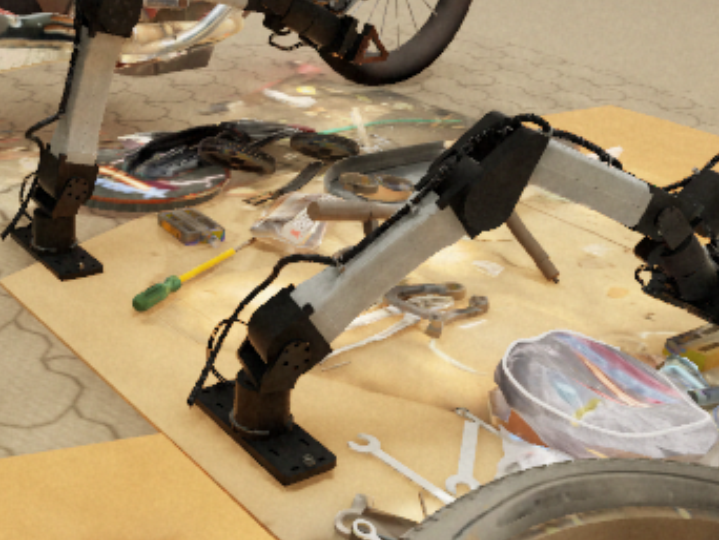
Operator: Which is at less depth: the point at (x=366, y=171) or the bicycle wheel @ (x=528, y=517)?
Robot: bicycle wheel @ (x=528, y=517)
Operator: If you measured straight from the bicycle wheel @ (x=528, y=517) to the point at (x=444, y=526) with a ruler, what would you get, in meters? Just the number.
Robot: 0.08
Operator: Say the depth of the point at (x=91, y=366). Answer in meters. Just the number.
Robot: 1.36
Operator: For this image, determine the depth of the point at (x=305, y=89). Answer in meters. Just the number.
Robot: 2.63
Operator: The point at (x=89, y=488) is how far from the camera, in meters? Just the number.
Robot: 1.13
